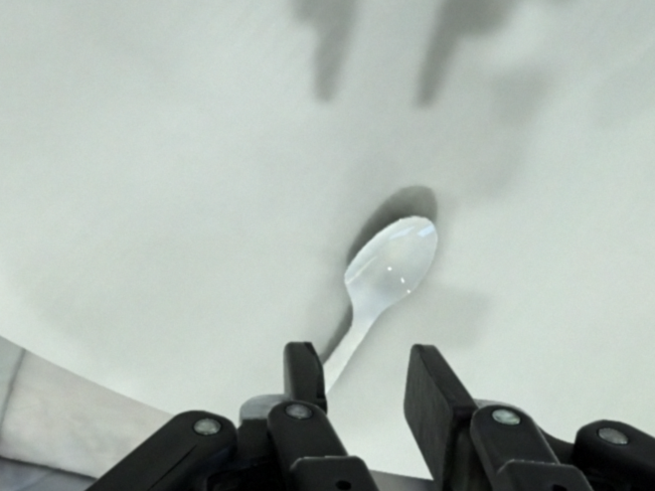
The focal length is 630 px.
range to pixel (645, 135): 23.8 centimetres
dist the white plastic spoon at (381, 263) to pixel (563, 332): 9.5 centimetres
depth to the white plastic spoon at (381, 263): 26.7 centimetres
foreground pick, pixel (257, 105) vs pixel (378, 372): pixel (257, 105)
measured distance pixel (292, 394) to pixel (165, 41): 12.9 centimetres
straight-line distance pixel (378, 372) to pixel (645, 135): 15.1 centimetres
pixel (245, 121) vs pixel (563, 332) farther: pixel (563, 332)
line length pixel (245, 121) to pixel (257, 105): 0.8 centimetres
